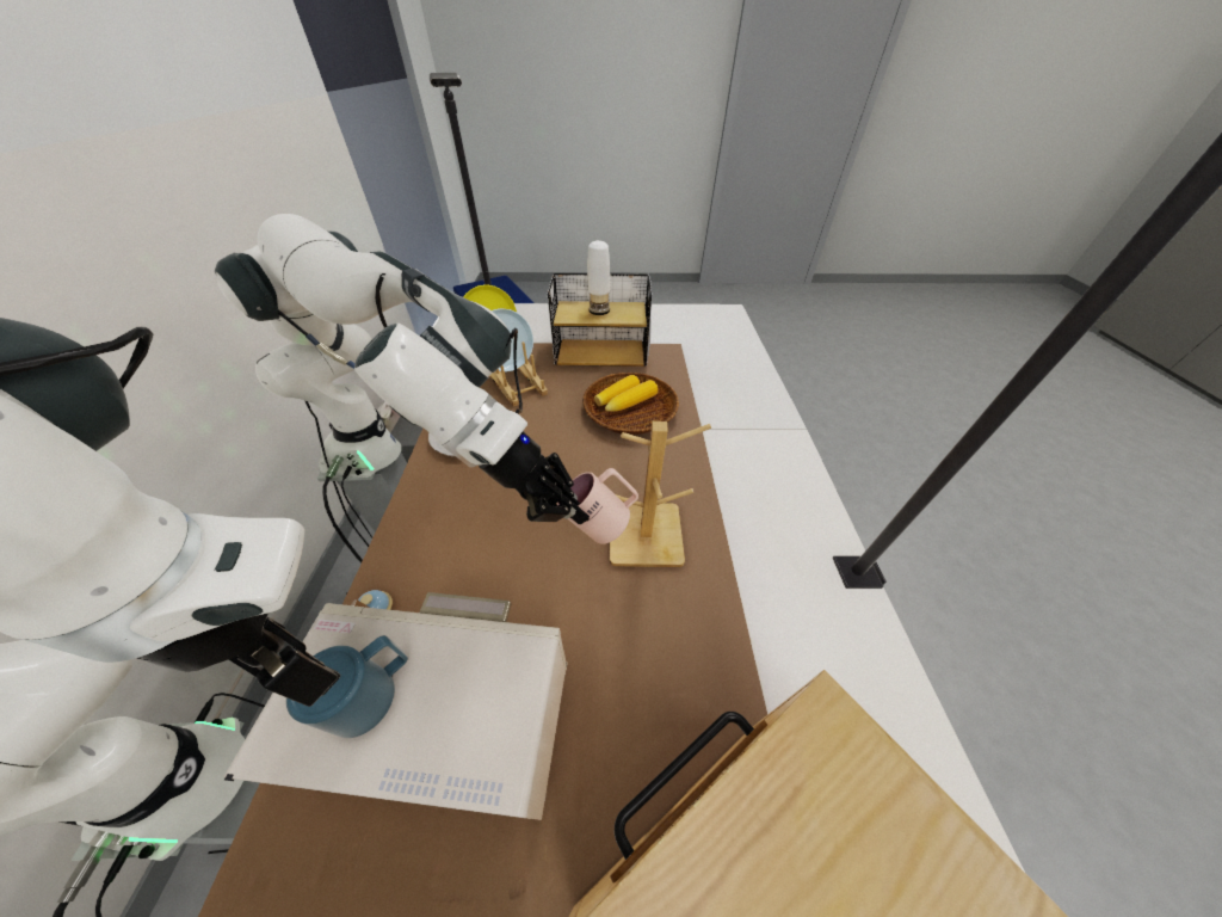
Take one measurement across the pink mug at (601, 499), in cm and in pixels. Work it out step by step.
Physical span ~ 10.5 cm
Edge pixels: (579, 528), (621, 476)
Span in the image = sqrt((621 - 579)**2 + (528 - 476)**2) = 67 px
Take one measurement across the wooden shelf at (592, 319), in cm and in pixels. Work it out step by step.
Physical span ~ 32.6 cm
Edge pixels: (550, 319), (651, 319)
Span in the image = 651 - 550 = 101 px
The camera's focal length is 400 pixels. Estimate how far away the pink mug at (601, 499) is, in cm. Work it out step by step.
Depth = focal length * physical span / span in the image = 400 * 10.5 / 67 = 62.7 cm
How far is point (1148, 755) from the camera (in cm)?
125.3
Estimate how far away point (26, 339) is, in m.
0.243
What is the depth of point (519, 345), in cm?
128.2
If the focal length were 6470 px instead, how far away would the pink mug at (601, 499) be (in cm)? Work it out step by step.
Depth = focal length * physical span / span in the image = 6470 * 10.5 / 67 = 1014.0 cm
